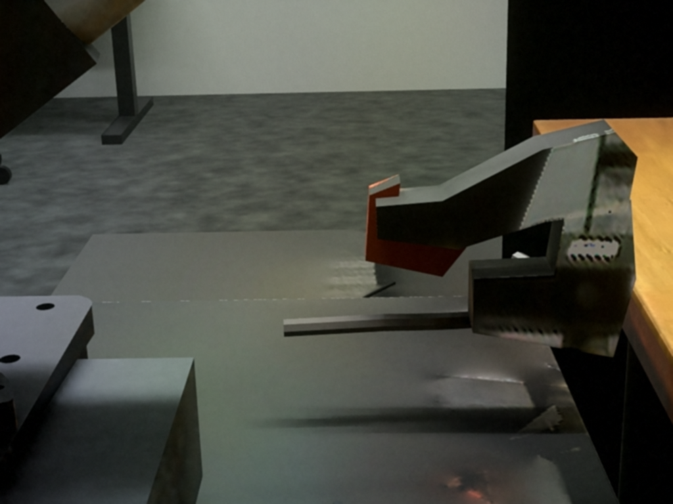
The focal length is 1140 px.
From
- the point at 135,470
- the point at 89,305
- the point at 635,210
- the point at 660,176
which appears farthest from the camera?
the point at 660,176

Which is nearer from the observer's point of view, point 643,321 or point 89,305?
point 89,305

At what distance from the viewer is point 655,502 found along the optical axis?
0.84 meters

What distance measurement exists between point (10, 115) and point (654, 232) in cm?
43.2

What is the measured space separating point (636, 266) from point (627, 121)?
0.31m

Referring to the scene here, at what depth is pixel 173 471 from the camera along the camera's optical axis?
0.31m

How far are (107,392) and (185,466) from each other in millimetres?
32

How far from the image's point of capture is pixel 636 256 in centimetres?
56.4

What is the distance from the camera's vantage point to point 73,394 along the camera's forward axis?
0.33 meters

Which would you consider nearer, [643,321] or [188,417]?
[188,417]

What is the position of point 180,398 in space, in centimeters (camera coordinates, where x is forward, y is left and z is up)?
(32.9, 4.5, -4.2)

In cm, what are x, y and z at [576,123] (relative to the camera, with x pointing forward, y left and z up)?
(83.3, -17.5, 9.4)

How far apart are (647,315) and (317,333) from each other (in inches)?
6.03

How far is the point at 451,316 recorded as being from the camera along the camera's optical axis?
17.44 inches

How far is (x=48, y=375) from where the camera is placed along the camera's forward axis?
323 mm

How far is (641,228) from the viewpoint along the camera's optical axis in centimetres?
60.4

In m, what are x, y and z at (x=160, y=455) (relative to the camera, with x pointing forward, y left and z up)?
(0.297, 0.046, -0.053)

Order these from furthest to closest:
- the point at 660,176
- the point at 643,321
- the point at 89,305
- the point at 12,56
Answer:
the point at 660,176 > the point at 643,321 > the point at 89,305 > the point at 12,56

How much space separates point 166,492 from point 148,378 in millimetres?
47

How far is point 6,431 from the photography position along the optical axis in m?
0.29

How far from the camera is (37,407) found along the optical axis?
309 mm

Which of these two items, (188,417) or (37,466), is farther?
(188,417)

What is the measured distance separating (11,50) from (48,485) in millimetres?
114
